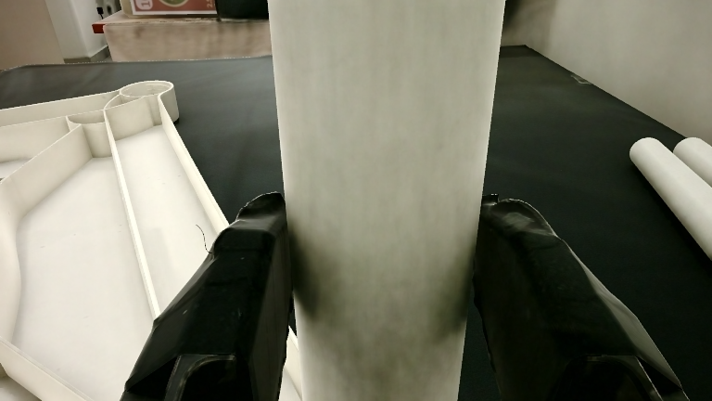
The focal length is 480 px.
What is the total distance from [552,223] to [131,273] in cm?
31.6

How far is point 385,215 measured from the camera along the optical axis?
2.88 inches

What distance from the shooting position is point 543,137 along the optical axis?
1.714 ft

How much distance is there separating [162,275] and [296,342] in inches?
5.69

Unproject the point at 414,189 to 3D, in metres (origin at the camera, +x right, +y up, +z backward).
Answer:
(0.009, 0.002, -0.071)

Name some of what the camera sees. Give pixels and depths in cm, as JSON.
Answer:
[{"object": "white table leg", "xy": [652, 152], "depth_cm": 42.3}]

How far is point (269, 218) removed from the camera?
8.8cm

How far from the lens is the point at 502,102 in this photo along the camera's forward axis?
619 mm

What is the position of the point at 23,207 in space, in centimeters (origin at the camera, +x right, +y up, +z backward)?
(-27.0, -0.6, -39.0)

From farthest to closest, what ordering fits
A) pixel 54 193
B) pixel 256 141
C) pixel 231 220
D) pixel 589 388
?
pixel 256 141 > pixel 54 193 > pixel 231 220 > pixel 589 388

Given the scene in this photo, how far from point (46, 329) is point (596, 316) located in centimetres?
31.5

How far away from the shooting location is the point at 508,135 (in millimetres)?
530

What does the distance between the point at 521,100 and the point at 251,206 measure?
595 mm

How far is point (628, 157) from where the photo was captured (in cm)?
47.9

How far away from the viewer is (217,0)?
111.3 cm

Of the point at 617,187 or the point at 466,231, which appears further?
the point at 617,187

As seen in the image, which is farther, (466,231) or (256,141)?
(256,141)

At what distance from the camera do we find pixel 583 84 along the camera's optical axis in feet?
2.214
